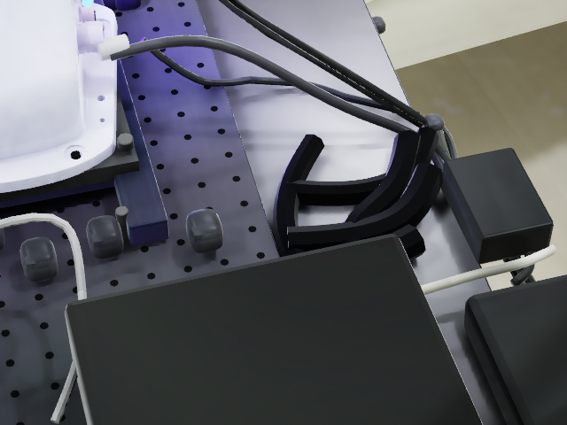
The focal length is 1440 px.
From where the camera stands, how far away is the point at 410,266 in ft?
2.980

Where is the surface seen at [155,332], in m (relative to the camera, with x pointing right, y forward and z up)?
(-0.077, 0.870, -0.072)

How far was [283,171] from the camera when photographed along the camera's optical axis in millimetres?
1079

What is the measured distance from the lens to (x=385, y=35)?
5.986ft

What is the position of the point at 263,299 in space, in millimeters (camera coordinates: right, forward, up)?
(-12, 888, -54)

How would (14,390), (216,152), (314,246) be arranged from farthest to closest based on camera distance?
1. (216,152)
2. (314,246)
3. (14,390)

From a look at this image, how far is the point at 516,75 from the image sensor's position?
7.408 ft

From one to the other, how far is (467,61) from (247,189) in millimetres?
1288

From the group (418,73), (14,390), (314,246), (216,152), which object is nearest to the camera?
(14,390)

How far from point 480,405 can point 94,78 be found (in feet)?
1.218

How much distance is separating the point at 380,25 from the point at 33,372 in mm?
440

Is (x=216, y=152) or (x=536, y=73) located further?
(x=536, y=73)

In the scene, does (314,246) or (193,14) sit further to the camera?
(193,14)

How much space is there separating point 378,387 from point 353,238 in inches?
7.14

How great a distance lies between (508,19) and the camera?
1896 millimetres

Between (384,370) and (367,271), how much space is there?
7.7cm

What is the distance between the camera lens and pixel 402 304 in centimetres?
88.6

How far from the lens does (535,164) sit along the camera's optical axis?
2.129 metres

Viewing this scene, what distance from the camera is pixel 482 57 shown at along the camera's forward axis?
2.287 meters

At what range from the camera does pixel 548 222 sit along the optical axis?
1006 mm

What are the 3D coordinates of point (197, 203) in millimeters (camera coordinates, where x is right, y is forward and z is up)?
(-62, 1041, 7)

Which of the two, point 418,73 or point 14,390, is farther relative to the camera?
point 418,73

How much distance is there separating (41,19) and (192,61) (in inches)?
6.97
